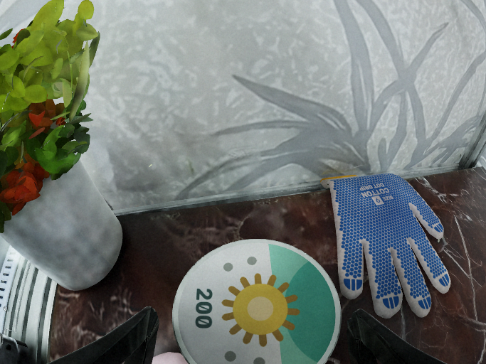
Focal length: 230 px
Where does the potted plant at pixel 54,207 sit laterally compared with the fingertips?
a. 0.130 meters to the right
b. 0.130 meters to the left
Answer:
b
Where does the spot at pixel 117,256 sit laterally compared with the fingertips?
a. 0.125 meters to the right
b. 0.125 meters to the left
Answer:
b
Where does the spot at pixel 288,192 sit laterally compared with the fingertips?
a. 0.051 meters to the right
b. 0.051 meters to the left
Answer:
a
Where does the spot at pixel 393,217 sit laterally compared with the fingertips?
a. 0.151 meters to the right
b. 0.151 meters to the left
Answer:
a
Tell me how far into the scene the potted plant sits, measured from the camera.
a. 0.066 meters
b. 0.108 meters
Answer:
b
